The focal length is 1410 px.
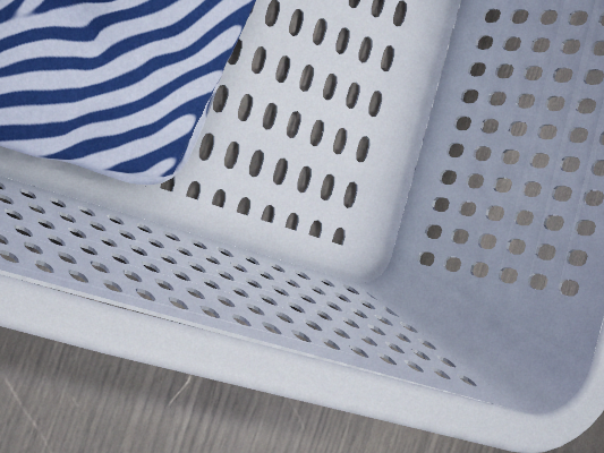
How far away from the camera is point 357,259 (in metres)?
0.529

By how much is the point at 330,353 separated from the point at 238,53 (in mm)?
136

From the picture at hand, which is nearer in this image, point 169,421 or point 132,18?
point 132,18

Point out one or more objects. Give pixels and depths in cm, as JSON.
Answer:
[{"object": "white plastic basket", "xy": [537, 339], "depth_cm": 47.3}]

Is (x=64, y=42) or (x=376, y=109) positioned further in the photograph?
(x=376, y=109)

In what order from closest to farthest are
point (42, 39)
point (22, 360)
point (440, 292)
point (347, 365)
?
point (347, 365) → point (42, 39) → point (22, 360) → point (440, 292)

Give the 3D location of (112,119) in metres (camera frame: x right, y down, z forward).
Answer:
(-0.062, -0.035, 0.460)

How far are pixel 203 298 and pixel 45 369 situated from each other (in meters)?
0.084

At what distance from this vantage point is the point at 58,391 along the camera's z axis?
1.579 feet

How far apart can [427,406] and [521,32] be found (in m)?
0.157

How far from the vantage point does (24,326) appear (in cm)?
36.6

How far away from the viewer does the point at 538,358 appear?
469mm

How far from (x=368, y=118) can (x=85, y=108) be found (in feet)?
0.392

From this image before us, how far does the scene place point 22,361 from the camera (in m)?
0.475

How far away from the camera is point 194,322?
1.280 feet

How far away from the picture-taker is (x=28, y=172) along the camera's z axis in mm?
468

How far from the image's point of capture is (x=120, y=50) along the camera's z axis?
460mm

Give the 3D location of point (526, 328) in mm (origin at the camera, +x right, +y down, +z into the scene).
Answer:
(76, 35, 478)
